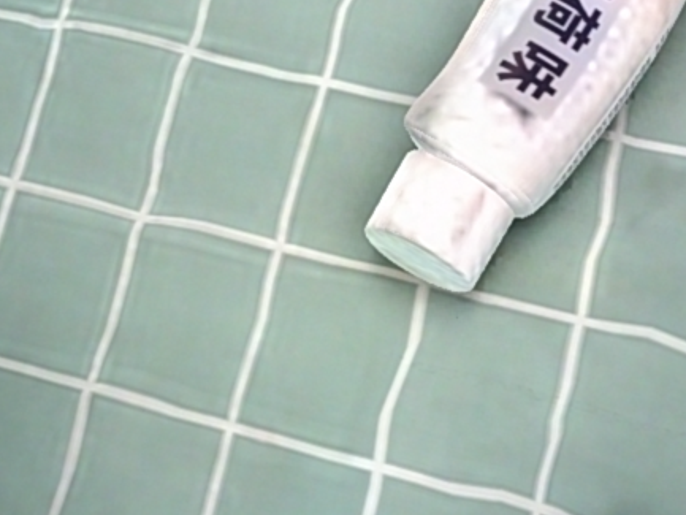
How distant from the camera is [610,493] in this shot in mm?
210

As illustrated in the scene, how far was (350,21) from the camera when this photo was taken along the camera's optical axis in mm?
234

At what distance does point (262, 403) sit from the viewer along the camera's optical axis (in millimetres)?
222

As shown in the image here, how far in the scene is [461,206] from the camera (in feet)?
0.632

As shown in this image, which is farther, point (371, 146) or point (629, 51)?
point (371, 146)

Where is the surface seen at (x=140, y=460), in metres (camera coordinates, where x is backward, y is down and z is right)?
(-0.225, 0.052, -0.052)

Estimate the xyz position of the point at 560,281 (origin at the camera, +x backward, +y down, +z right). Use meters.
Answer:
(-0.218, 0.006, 0.054)

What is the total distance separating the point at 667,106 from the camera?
22.0 cm

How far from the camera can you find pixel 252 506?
0.219m

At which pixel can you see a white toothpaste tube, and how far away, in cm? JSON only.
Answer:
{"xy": [526, 86], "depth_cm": 19.5}

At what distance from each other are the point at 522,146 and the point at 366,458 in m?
0.085

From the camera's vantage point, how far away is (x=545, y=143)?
0.195m

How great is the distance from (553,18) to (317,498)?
0.129 m

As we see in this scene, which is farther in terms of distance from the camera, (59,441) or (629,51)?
(59,441)

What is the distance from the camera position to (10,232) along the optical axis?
237 millimetres

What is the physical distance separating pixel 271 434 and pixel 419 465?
38 millimetres

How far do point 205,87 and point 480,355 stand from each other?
4.04 inches
